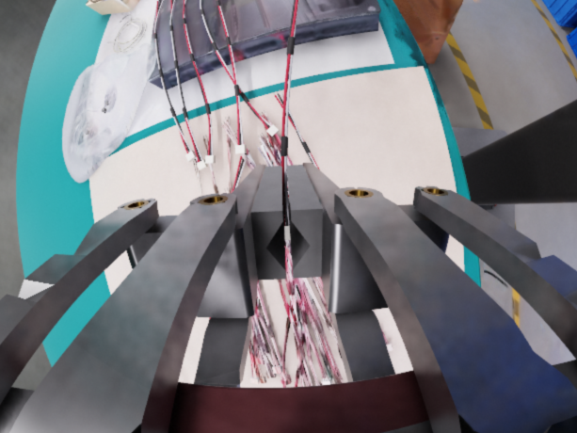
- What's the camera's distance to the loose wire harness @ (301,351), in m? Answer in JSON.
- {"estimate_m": 0.176}
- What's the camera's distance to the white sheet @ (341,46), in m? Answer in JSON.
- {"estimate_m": 0.177}
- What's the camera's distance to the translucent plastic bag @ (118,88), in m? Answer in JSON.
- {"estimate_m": 0.215}
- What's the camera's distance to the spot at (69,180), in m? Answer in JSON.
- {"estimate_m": 0.268}
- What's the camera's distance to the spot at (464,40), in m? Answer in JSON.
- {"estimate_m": 0.771}
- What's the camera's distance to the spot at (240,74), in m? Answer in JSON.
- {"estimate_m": 0.199}
